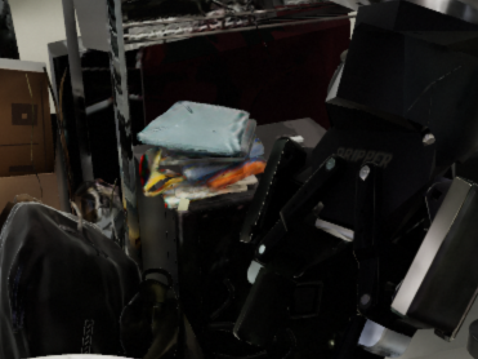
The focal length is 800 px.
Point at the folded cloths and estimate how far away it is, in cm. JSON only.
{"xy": [222, 153], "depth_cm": 137.7}
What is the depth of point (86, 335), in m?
1.38
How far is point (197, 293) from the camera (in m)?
1.50
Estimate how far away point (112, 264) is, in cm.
147.0
